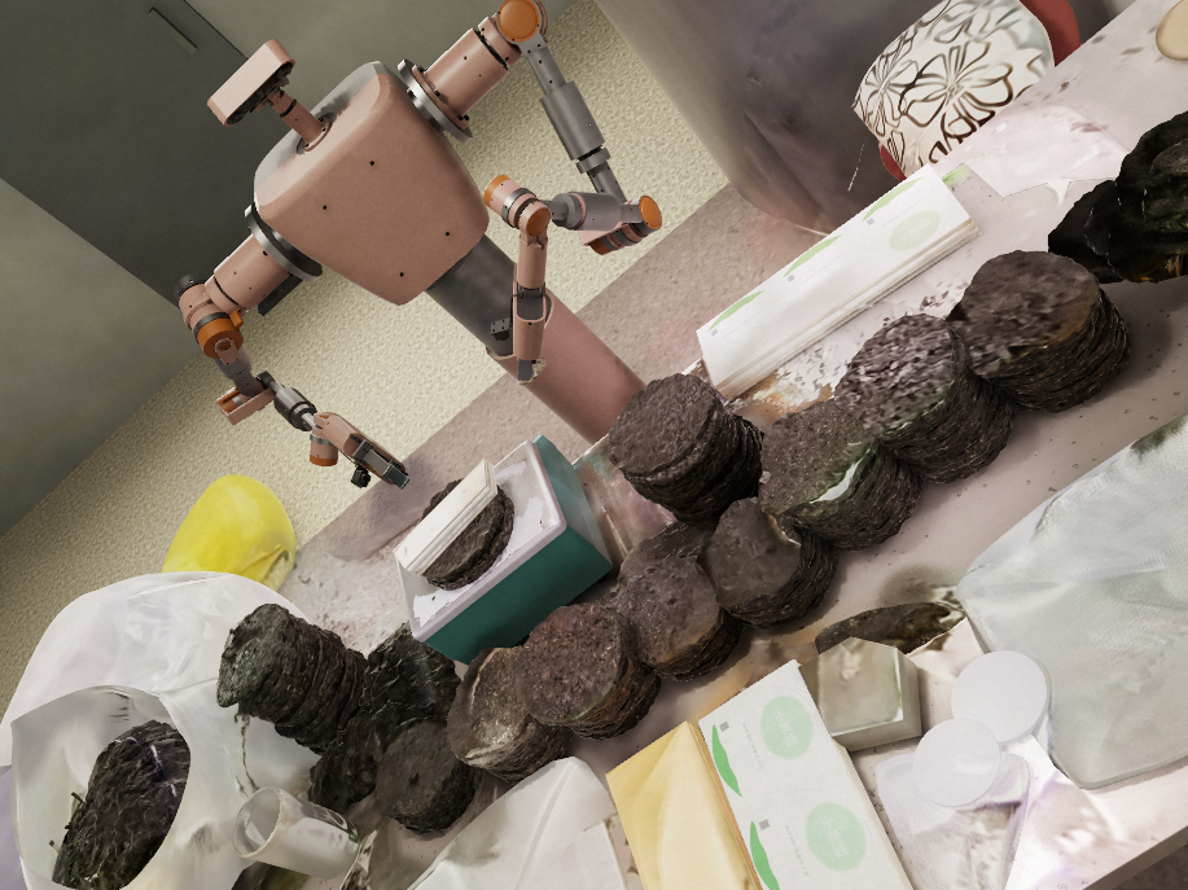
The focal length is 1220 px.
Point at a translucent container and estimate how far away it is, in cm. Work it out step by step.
Pixel: (261, 819)
Opposite edges: (237, 816), (357, 847)
Size in pixels = √((357 - 237)² + (847 - 816)²) = 124 px
Physical size ≈ 21.3 cm
Depth = focal length · physical size / size in pixels = 1220 · 21.3 / 124 = 209.6 cm
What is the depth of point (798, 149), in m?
2.953
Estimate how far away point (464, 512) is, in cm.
203.6
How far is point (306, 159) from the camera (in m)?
2.034
